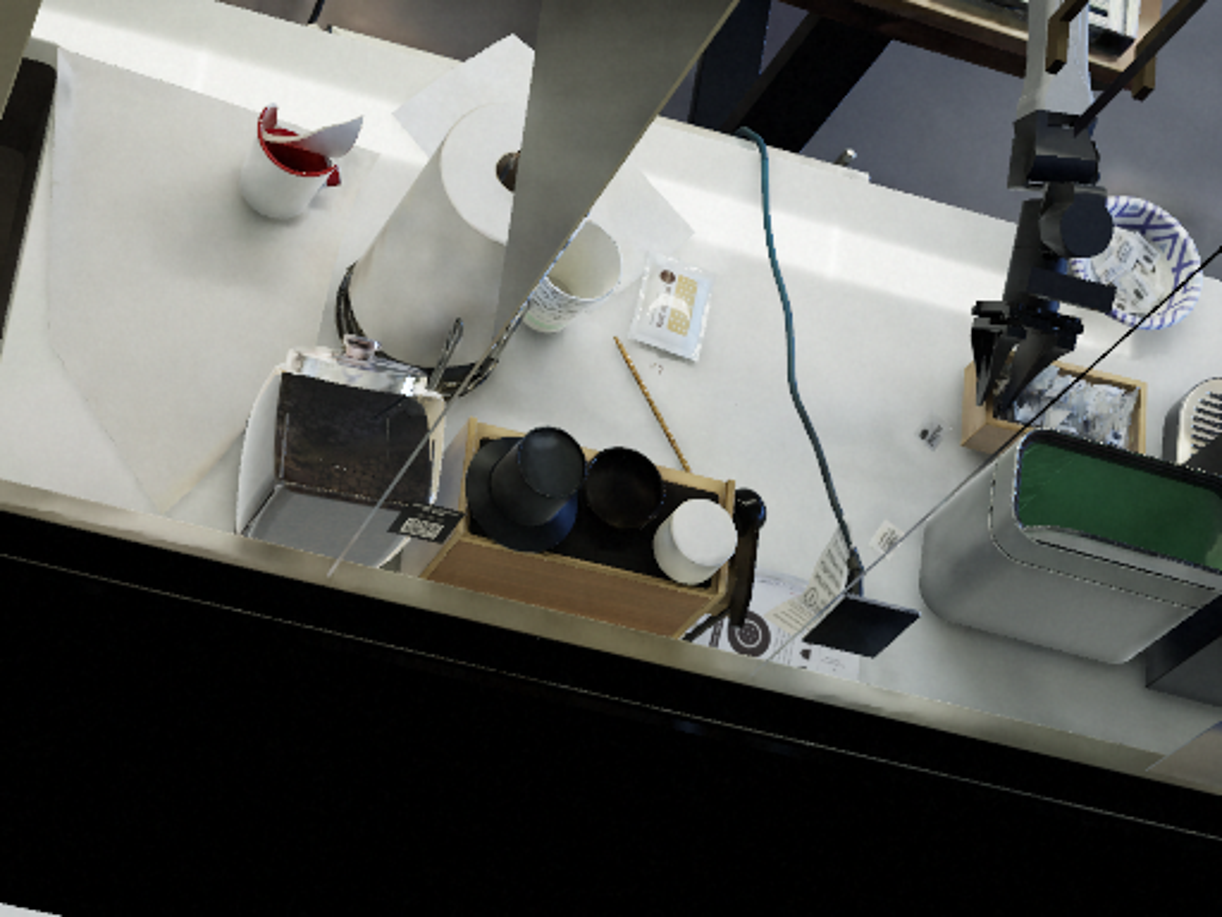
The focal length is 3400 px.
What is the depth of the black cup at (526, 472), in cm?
313.0
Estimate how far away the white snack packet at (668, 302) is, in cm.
340.0
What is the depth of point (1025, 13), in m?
3.762
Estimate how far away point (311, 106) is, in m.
3.327
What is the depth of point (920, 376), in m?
3.440
